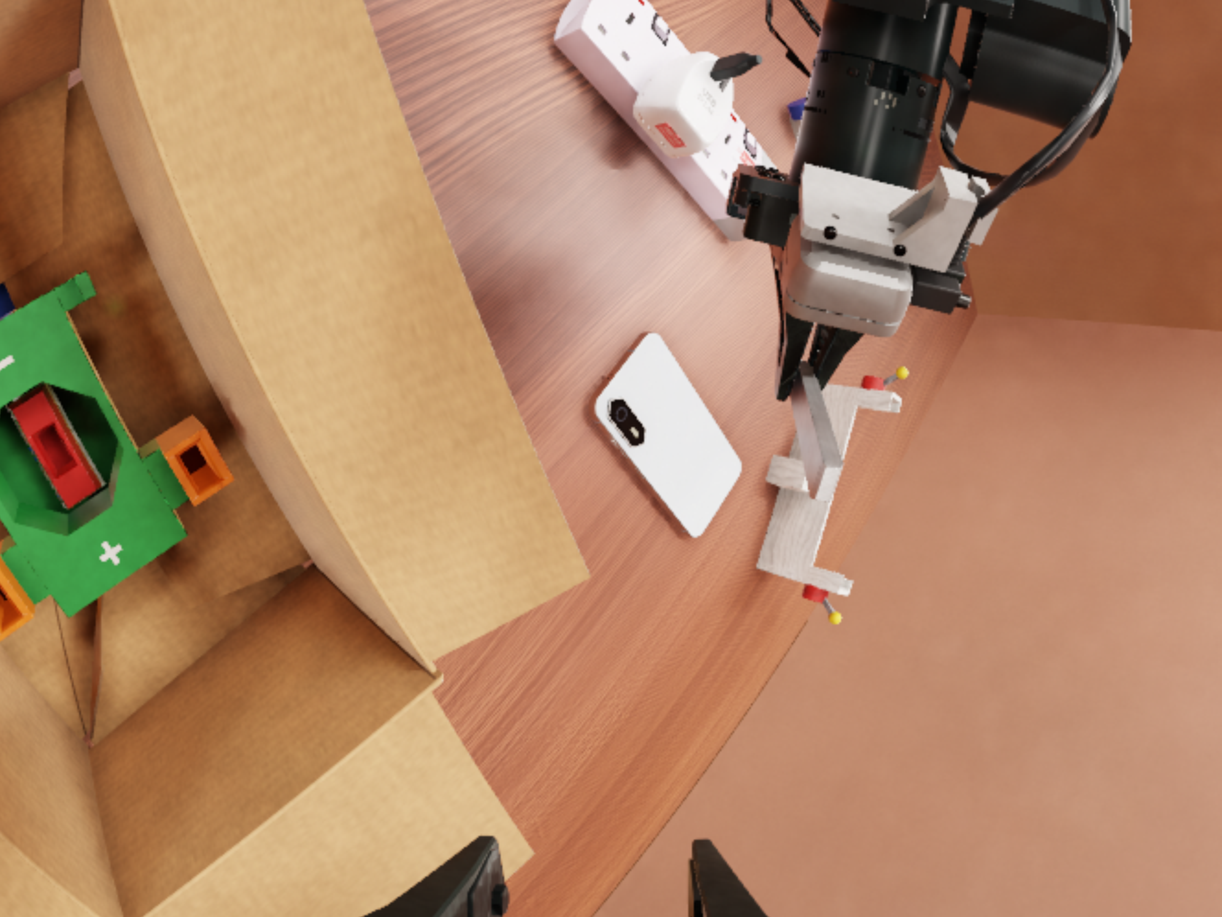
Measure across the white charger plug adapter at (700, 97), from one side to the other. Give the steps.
Real size ≈ 5.1 cm
Edges: (655, 71), (728, 114)
Size in pixels = √((728 - 655)² + (114 - 71)²) = 85 px
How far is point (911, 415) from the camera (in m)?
0.761
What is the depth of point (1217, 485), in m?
0.528
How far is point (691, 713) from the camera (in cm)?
54.6
